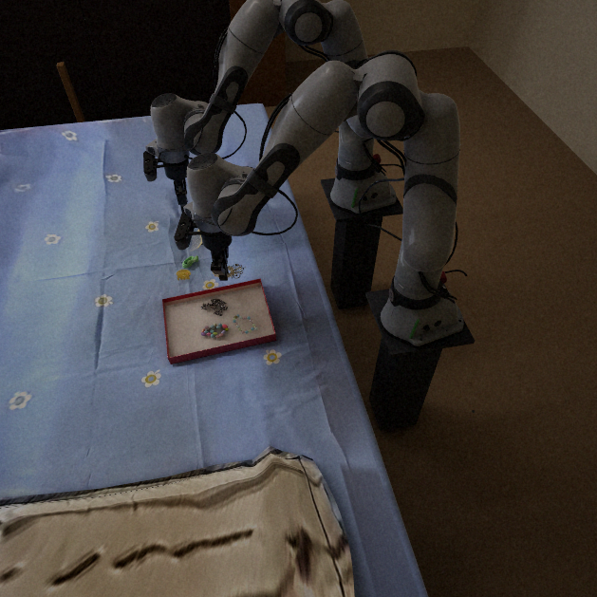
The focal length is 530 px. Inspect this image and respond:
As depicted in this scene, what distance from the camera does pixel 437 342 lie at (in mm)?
1410

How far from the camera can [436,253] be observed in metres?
1.10

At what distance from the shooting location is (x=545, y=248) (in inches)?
96.34

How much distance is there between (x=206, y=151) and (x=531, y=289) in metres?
1.55

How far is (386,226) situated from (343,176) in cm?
88.9

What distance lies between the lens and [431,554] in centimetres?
155.3

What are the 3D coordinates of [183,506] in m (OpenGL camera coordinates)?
(-0.227, -0.410, -1.044)

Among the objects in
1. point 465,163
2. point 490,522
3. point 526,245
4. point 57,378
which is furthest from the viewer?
point 465,163

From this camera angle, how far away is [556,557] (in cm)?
155.1

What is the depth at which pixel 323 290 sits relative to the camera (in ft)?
4.96

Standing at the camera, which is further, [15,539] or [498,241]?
[498,241]

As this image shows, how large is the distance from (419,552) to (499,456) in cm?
43.6

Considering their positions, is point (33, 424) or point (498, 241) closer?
point (33, 424)

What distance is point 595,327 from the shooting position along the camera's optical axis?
2.13m

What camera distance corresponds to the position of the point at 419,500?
1.66 metres

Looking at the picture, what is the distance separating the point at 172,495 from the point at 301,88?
837 millimetres

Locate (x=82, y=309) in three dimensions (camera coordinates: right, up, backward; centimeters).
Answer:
(-60.9, -3.2, -148.5)

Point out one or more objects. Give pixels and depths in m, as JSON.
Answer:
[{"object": "red open box tray", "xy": [185, 343], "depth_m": 1.405}]
